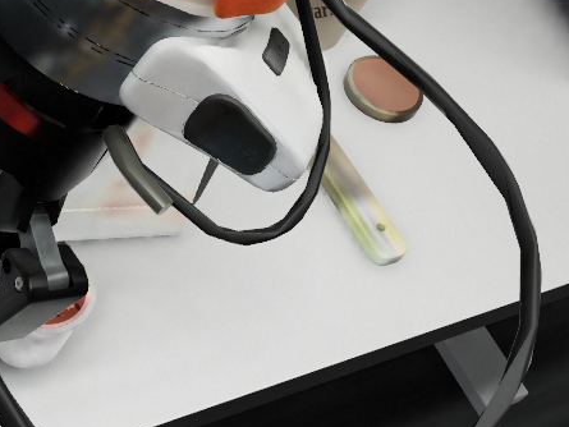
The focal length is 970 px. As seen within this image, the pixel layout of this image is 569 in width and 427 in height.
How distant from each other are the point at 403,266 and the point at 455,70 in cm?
19.6

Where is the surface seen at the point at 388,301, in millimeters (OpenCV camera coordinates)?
(61, 52, 579)

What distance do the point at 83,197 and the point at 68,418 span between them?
11.4 cm

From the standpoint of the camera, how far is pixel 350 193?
1.987 feet

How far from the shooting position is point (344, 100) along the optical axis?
67.0cm

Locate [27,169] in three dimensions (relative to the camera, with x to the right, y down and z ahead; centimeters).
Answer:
(-9.0, -1.5, 33.3)

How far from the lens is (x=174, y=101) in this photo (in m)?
0.302

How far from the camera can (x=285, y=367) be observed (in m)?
0.529

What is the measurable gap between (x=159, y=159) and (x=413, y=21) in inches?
12.73

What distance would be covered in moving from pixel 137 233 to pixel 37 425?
0.413ft

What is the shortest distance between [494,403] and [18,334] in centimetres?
20.3

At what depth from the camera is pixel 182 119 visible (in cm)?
30.8

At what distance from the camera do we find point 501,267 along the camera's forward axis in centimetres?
62.4

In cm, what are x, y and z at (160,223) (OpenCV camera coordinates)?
(-7.0, 0.5, 53.9)

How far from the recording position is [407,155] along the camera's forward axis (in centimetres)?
65.8

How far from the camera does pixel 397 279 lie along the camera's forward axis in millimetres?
591

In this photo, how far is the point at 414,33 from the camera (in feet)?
2.422

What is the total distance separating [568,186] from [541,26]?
0.168 m
